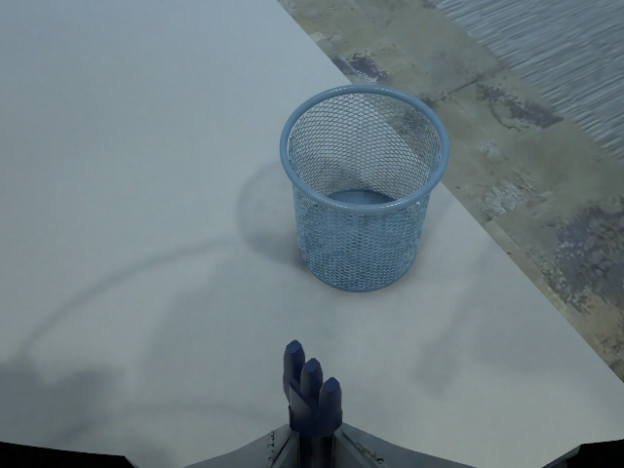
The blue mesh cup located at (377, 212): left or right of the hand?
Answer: Right.
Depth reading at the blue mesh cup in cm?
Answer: 26.2 cm.
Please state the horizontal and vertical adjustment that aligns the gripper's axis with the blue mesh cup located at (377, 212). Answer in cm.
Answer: Right 3.2 cm / down 3.6 cm.
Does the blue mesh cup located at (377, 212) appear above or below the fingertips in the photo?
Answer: Above.
